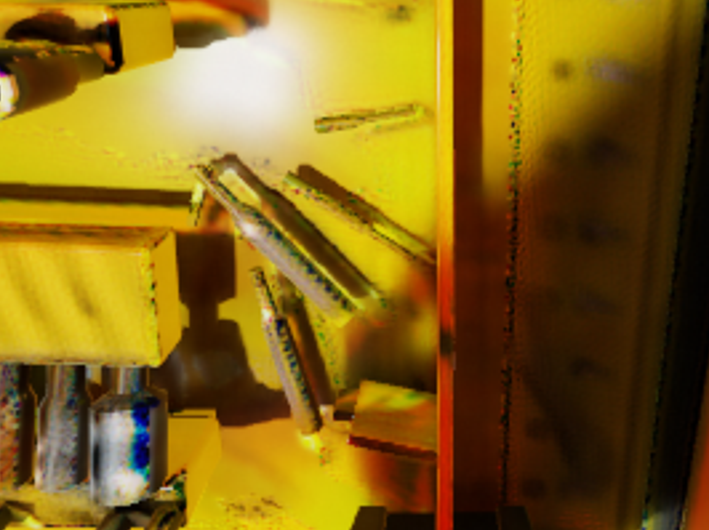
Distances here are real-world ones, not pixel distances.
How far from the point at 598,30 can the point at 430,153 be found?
0.093ft

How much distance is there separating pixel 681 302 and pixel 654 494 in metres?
0.037

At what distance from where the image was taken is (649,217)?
0.260ft

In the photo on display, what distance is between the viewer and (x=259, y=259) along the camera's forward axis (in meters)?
0.095

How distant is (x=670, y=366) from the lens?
9.2 cm

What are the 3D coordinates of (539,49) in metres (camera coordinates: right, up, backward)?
(0.025, 0.029, -0.071)

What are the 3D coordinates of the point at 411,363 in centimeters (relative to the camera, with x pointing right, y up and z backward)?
(1.1, -1.4, -9.9)

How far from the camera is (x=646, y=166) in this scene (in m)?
0.076

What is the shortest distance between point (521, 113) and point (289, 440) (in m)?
0.067

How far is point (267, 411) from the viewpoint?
10.7 centimetres

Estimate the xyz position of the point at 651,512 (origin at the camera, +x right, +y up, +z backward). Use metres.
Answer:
(0.052, -0.041, -0.105)

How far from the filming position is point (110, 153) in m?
0.090

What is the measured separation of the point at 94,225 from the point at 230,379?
34mm

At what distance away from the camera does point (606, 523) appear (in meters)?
0.105

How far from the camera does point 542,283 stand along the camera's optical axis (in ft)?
0.284

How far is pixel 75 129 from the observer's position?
89 mm
